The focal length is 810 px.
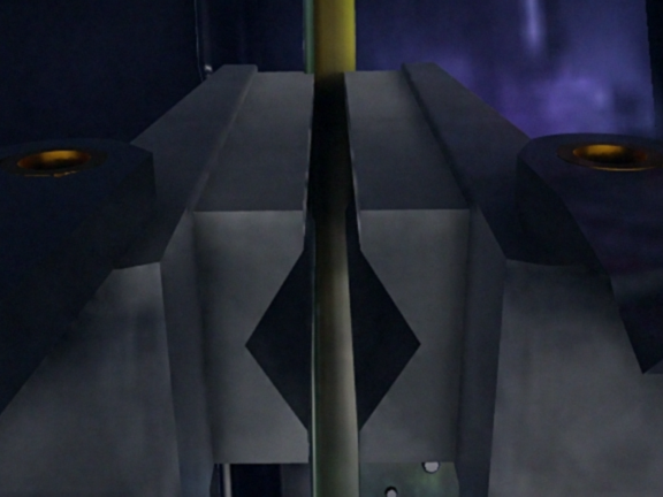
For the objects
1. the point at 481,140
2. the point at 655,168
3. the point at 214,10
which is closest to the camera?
the point at 655,168

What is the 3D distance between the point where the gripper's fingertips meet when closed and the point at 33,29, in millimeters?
107

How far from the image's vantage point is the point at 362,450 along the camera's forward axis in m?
0.063

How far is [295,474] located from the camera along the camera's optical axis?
170 mm

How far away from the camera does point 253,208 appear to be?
56 mm

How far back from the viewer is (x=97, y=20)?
18.1 cm

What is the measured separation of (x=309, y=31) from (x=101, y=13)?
9.3 cm

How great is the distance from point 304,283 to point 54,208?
0.048m

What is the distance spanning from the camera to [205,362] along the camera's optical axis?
6.1cm

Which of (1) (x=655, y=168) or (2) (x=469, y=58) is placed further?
(2) (x=469, y=58)

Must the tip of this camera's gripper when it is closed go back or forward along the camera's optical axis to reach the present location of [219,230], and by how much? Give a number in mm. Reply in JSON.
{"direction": "back", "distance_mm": 53}

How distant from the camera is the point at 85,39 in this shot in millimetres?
182

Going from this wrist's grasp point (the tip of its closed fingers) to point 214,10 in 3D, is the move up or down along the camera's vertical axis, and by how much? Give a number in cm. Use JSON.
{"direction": "up", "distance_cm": 3.3}

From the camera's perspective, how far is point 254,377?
0.200 ft

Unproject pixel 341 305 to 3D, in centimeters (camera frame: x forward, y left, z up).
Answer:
(11.1, -0.1, -0.8)

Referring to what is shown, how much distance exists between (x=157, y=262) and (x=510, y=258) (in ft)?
0.063

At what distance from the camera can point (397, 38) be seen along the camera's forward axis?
171 mm

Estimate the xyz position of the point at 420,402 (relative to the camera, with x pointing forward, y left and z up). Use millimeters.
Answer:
(62, -7, -12)

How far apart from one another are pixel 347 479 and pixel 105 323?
0.074 metres

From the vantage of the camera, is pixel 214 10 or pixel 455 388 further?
pixel 214 10

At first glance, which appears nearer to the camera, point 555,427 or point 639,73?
point 555,427

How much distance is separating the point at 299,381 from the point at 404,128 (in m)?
0.027

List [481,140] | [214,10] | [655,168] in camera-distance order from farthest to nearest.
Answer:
[214,10] > [481,140] > [655,168]

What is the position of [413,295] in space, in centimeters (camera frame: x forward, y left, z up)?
(5.8, -0.6, -0.3)

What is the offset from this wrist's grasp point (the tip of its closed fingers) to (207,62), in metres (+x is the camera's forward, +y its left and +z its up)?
(0.046, 0.023, 0.023)

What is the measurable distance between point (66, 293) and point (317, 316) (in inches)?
2.86

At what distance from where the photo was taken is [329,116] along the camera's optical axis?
0.360 feet
